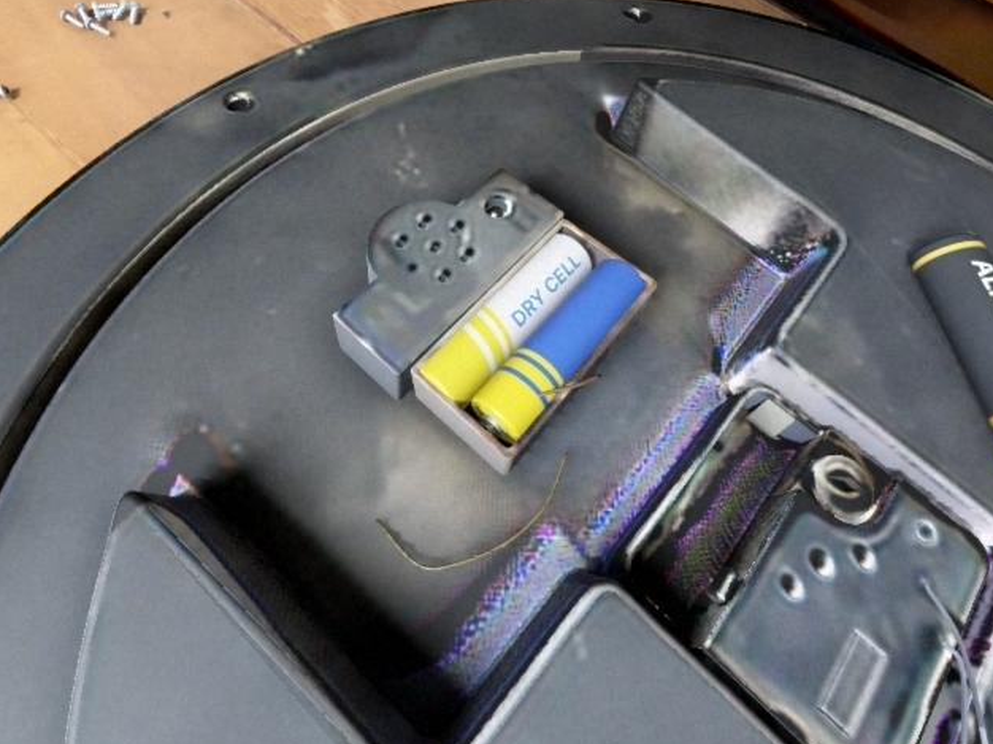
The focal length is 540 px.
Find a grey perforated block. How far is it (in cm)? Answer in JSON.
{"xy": [424, 291], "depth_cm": 12.1}
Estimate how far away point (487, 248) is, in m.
0.128
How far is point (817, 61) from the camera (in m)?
0.198
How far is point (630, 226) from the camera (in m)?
0.155
